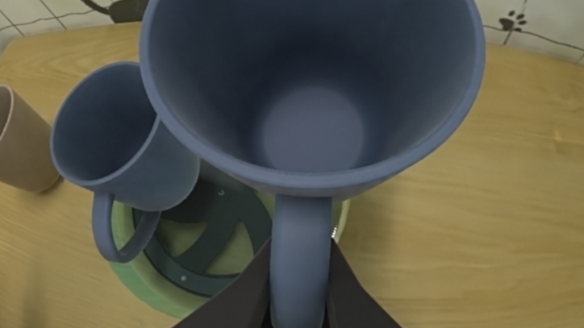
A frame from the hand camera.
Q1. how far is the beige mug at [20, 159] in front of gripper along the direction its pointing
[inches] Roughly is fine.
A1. around 4 in

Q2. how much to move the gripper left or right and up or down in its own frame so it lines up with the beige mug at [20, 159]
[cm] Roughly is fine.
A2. 26 cm left, 4 cm down

